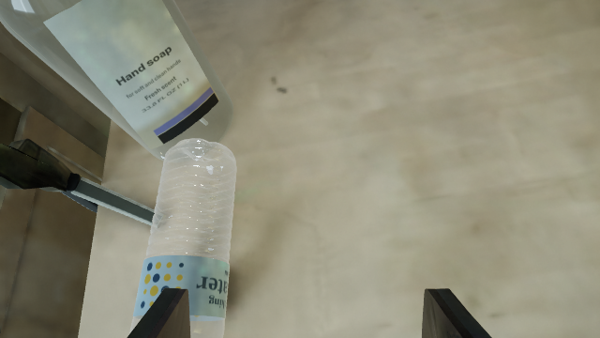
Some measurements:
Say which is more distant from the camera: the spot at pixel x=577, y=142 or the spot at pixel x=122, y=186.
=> the spot at pixel x=122, y=186
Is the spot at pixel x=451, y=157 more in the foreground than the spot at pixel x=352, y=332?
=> nope
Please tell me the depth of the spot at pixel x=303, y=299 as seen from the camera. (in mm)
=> approximately 273 mm
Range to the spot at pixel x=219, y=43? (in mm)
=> approximately 408 mm
